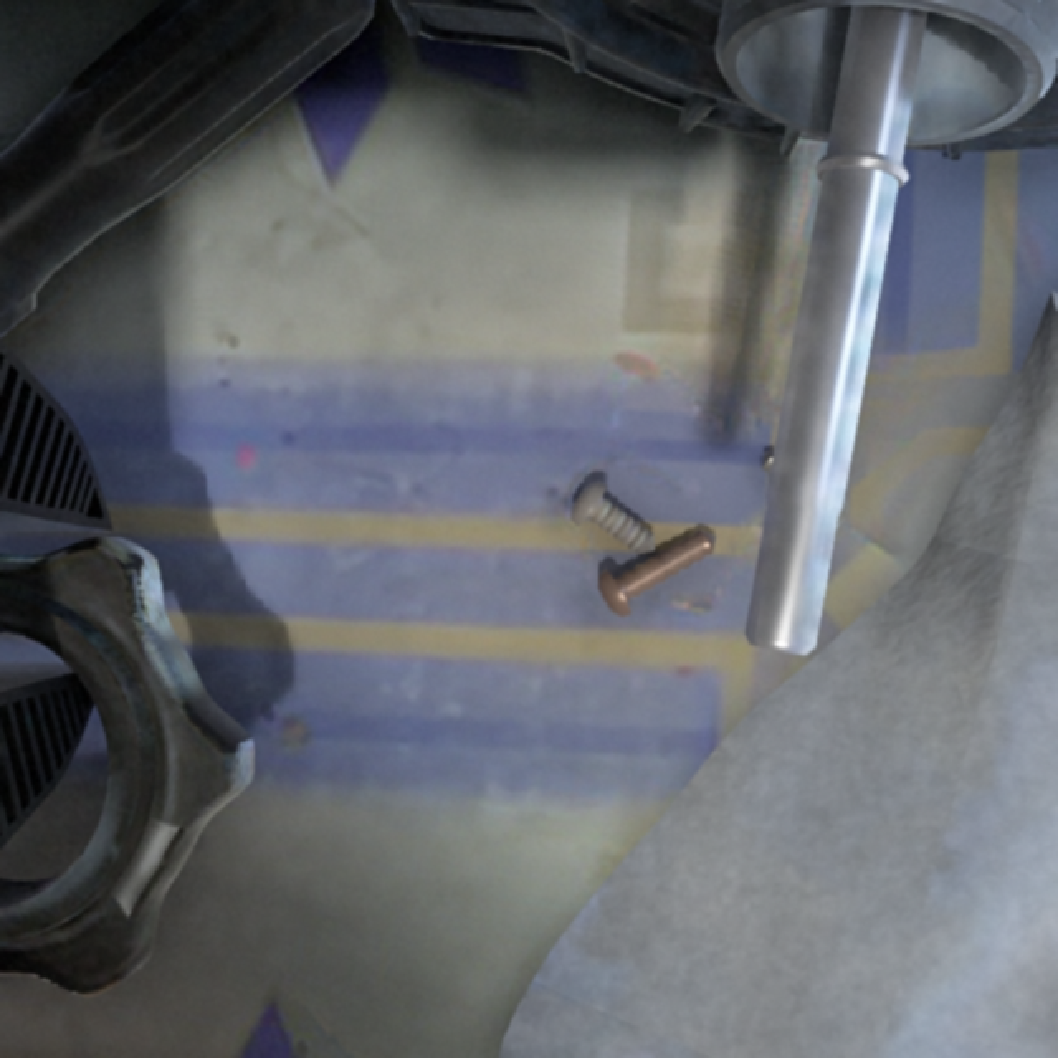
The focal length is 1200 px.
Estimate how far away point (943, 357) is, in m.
0.194
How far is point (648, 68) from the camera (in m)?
0.179
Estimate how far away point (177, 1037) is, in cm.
20.4
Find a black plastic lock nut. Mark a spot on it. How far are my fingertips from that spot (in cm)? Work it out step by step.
Where the fingertips would meet: at (22, 596), depth: about 18.0 cm
Black plastic lock nut: at (106, 911), depth: about 16.8 cm
Forward = object depth - fingertip depth = 16.8 - 18.0 = -1.2 cm
Right of the fingertips: about 1.7 cm
Down from the fingertips: about 4.4 cm
Total distance = sqrt(forward^2 + right^2 + down^2) = sqrt((-1.2)^2 + 1.7^2 + 4.4^2) = 4.9 cm
